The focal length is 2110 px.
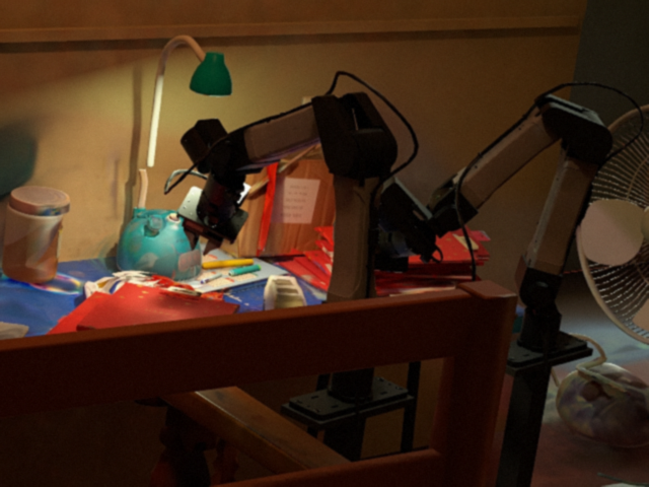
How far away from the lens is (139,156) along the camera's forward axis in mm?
3665

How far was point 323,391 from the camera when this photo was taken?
3154 millimetres

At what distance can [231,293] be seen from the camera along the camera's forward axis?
3.612 metres

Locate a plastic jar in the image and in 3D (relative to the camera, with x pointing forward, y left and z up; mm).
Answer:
[29, 259], at (3476, 485, -26)

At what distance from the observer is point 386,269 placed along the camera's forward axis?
137.18 inches

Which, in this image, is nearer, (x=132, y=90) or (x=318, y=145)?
(x=132, y=90)

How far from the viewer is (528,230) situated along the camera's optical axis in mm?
4366

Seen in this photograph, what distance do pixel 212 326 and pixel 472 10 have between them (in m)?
1.880

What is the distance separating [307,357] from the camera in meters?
2.399

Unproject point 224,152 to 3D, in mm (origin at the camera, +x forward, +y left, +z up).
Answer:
(3226, 153, 139)

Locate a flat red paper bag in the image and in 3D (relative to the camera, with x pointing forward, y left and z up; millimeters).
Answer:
[303, 273], at (3740, 37, -53)

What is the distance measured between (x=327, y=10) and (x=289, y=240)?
0.424m

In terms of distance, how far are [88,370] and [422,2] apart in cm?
189.6

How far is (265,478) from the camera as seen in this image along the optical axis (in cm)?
244.8

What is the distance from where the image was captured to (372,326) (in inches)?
96.23

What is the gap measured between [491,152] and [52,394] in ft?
4.350

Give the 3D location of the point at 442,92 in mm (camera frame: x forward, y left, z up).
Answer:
(4081, -228, 291)

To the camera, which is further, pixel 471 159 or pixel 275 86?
pixel 471 159

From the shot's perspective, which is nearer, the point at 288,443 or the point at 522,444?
the point at 288,443
